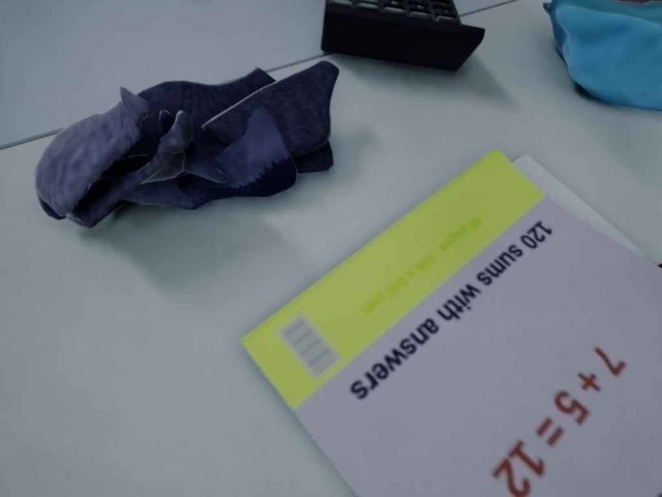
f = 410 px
(1) Distance from camera: which is greater, the surface at <50, 323> or the surface at <445, 431>?
Solution: the surface at <50, 323>
(2) The surface at <429, 169> vs the dark blue cloth @ <162, 148>: is the first one nearer the camera? Answer yes or no.
Solution: no
(3) Tell me the distance between the camera and the surface at <625, 44>.
Solution: 31.0 cm
(4) The surface at <408, 61> — depth?
Solution: 33.2 cm
(5) Tell me if the surface at <84, 481> is nearer to the camera than 10 cm. Answer yes or no.
Solution: no
(6) What's the z-distance of the surface at <467, 129> from the camera?
Solution: 31.2 cm
(7) Kindly provide the distance between the dark blue cloth @ <162, 148> and the surface at <467, 129>.
Solution: 22.5 cm
